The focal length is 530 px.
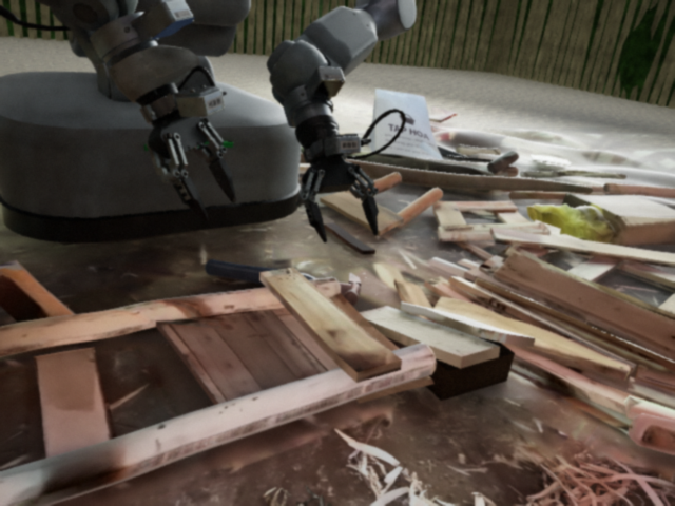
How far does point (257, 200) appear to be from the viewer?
1061 millimetres

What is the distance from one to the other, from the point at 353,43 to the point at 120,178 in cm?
46.2

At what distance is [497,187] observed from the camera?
5.091ft

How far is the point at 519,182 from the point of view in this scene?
60.32 inches

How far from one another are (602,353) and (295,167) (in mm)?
670

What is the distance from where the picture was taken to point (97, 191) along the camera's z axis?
886 mm

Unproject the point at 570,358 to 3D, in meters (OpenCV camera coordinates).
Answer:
(0.354, 0.161, 0.815)

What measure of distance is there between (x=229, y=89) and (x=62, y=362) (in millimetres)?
782

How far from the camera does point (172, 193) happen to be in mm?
957

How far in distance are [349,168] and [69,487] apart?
54.7cm

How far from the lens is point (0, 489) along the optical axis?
45.5 centimetres

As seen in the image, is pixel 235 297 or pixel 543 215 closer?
pixel 235 297

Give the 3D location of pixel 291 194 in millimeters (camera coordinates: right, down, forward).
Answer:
(-97, -124, 1134)

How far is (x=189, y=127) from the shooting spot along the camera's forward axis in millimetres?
687

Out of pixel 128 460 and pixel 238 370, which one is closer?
pixel 128 460

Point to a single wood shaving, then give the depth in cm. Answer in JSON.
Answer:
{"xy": [370, 449], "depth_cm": 61.6}

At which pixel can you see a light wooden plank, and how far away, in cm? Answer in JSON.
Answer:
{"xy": [328, 328], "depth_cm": 68.1}

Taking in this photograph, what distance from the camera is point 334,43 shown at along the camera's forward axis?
0.909 meters

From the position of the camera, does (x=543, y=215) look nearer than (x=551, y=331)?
No
